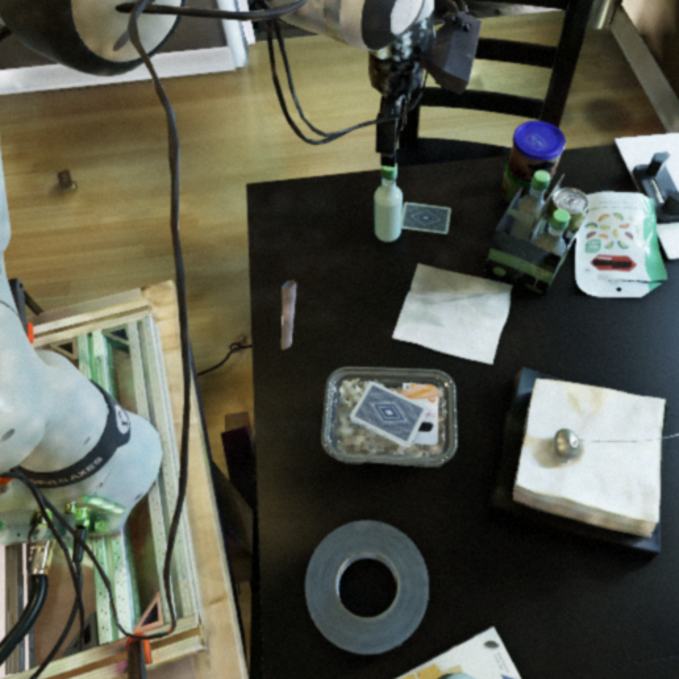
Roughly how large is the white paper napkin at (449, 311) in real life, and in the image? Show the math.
True size: about 16.7 cm
Edge pixels: (405, 300), (503, 325)
Size in pixels = sqrt((503 - 405)^2 + (325 - 300)^2) = 101 px
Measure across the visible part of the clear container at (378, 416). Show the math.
True size: about 17.2 cm
Edge pixels: (329, 416), (452, 416)
Size in pixels = 452 - 329 = 123 px
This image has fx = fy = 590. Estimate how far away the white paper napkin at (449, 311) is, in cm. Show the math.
Distance from the camera = focal length * true size / size in pixels = 590 * 16.7 / 101 = 97.6 cm
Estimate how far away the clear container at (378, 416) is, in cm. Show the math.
Distance from the camera = focal length * true size / size in pixels = 590 * 17.2 / 123 = 82.5 cm
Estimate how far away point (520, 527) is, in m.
0.81
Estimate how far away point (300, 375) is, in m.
0.94
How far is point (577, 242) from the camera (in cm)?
104.5
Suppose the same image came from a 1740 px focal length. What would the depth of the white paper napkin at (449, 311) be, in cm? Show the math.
Distance from the camera = focal length * true size / size in pixels = 1740 * 16.7 / 101 = 287.7 cm
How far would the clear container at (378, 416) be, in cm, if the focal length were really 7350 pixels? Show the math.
Distance from the camera = focal length * true size / size in pixels = 7350 * 17.2 / 123 = 1027.8 cm
